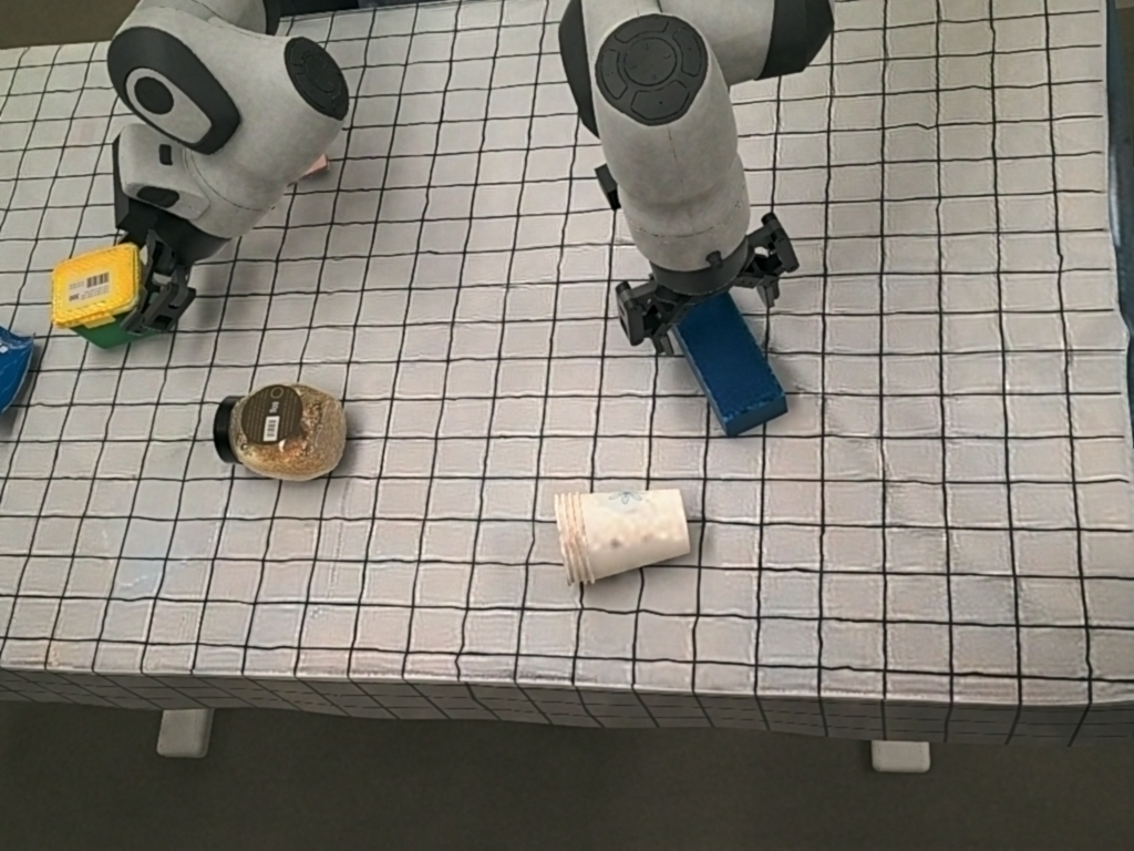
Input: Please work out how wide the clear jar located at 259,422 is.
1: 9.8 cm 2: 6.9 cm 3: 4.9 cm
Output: 1
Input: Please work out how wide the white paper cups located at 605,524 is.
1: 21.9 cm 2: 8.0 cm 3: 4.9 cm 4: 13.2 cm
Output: 2
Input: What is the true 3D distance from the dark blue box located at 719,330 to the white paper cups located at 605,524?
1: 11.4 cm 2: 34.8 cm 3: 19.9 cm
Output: 3
